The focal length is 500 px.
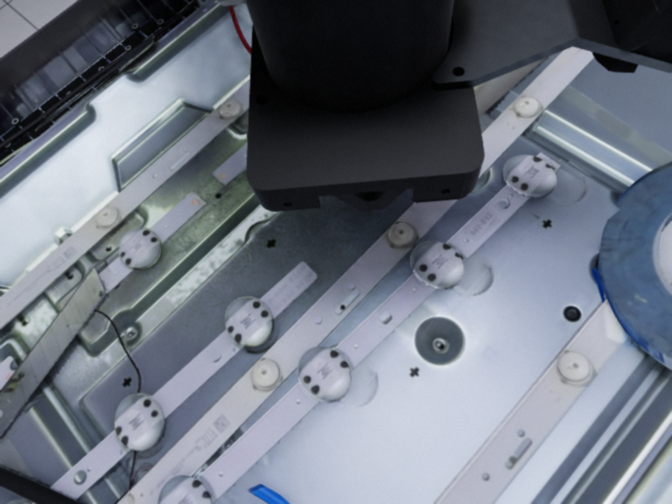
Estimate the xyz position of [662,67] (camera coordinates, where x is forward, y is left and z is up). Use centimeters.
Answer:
(15.3, -10.0, 5.6)

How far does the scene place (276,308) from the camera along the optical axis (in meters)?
0.27

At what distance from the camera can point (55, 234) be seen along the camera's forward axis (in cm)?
31.2

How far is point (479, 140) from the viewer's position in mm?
135

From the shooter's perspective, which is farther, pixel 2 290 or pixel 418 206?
pixel 2 290

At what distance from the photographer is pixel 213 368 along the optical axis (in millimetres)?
262

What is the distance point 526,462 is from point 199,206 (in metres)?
0.22

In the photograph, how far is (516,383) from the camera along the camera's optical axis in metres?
0.24

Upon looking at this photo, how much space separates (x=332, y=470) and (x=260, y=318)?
0.273ft

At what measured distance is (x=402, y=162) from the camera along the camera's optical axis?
13.5cm

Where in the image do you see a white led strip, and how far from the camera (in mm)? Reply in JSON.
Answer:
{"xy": [570, 384], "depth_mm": 234}

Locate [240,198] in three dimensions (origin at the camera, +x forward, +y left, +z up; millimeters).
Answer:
(305, 58, 33)

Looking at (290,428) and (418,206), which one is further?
(418,206)

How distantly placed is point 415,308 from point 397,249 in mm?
35

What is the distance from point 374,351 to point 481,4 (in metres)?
0.17

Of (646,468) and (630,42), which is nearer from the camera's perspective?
(630,42)

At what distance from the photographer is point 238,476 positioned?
237 mm

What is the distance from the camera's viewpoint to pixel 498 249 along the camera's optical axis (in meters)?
0.27
